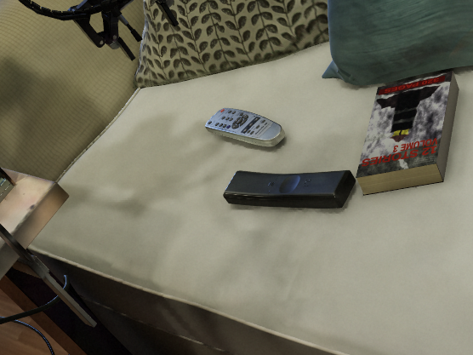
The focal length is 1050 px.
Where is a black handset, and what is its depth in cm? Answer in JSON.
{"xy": [248, 186], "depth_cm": 139.1}
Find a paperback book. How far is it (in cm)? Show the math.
Pixel: (393, 151)
Edges: (368, 126), (450, 140)
Apparent size = √((450 - 368)² + (140 - 126)²) = 83 px
Actual size ≈ 10.9 cm
Distance = focal length · actual size / apparent size = 1050 · 10.9 / 83 = 137.9 cm
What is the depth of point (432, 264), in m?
1.177
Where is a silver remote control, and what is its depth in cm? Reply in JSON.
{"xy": [266, 134], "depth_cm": 146.3}
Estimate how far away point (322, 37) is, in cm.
158.8
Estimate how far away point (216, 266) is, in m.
1.367
